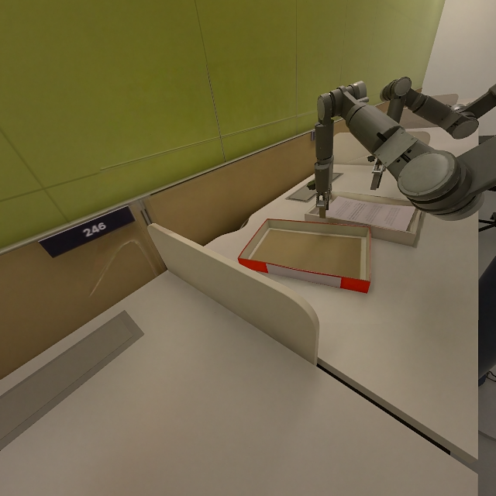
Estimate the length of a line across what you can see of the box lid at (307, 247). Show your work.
Real size ≈ 39.7 cm
Opposite edges: (252, 236), (371, 260)
Size in pixels = sqrt((371 - 252)^2 + (260 - 236)^2) = 121 px
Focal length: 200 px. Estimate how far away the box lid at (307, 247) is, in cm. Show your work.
Distance from the camera = focal length * real size / size in pixels = 200 * 39.7 / 121 = 65.6 cm
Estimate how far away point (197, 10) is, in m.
0.629
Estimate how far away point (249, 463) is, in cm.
30.8
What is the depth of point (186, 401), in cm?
38.9
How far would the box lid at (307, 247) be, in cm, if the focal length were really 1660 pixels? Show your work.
Distance from the camera = focal length * real size / size in pixels = 1660 * 39.7 / 121 = 544.6 cm
